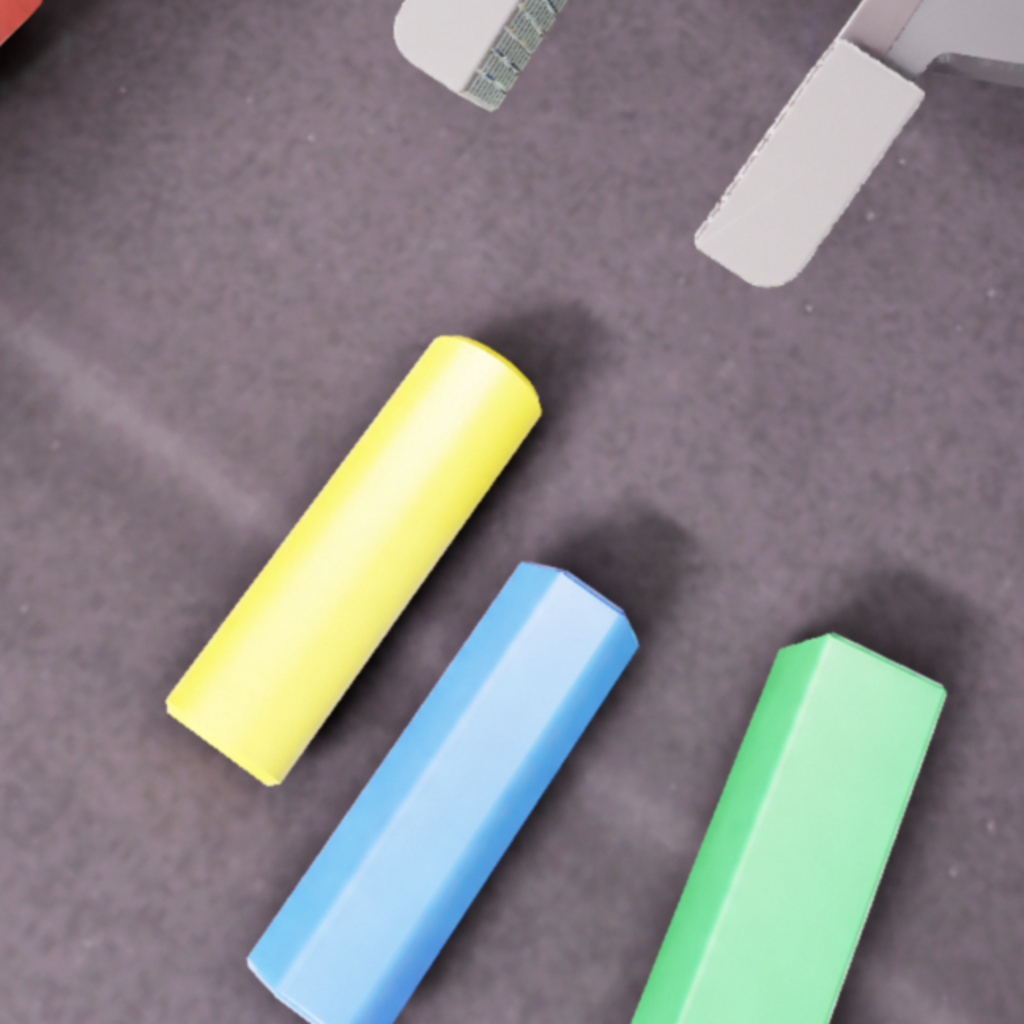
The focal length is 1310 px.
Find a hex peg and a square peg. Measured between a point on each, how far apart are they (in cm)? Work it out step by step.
Hex peg: pixel (352, 972), depth ≈ 13.3 cm
Square peg: pixel (782, 848), depth ≈ 13.9 cm
Gap in the image plane ≈ 4.7 cm
Depth gap = 13.9 - 13.3 = 0.6 cm
Total distance = √(gap in the image plane² + depth gap²) = √(4.7² + 0.6²) = 4.7 cm
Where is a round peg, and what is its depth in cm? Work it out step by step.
Position in the image: (462, 385)
Edges: (217, 749), (504, 359)
Apparent size = √((504 - 217)² + (749 - 359)²) = 484 px
Real size ≈ 5.3 cm
Distance from the camera = focal length × real size / apparent size = 1310 × 5.3 / 484 = 14.3 cm
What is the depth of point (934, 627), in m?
0.162
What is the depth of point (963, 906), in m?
0.154
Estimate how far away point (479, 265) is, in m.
0.169
